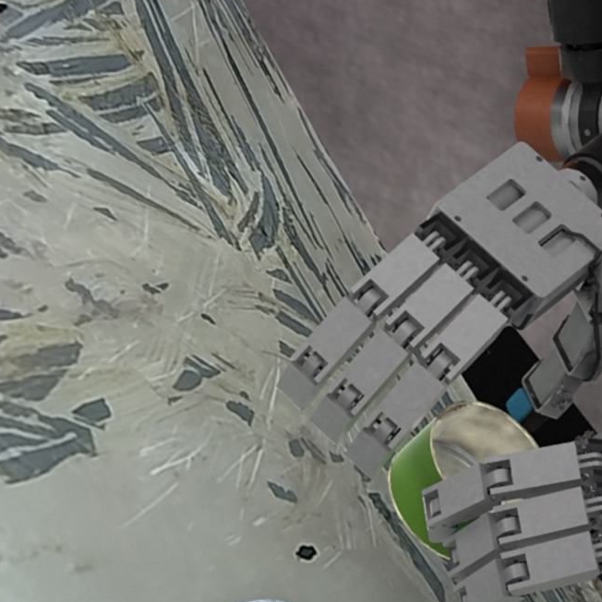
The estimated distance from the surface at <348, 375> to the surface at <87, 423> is 0.2 m.
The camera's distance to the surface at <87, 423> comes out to 2.2 m.
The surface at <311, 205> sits 2.5 m from the camera.
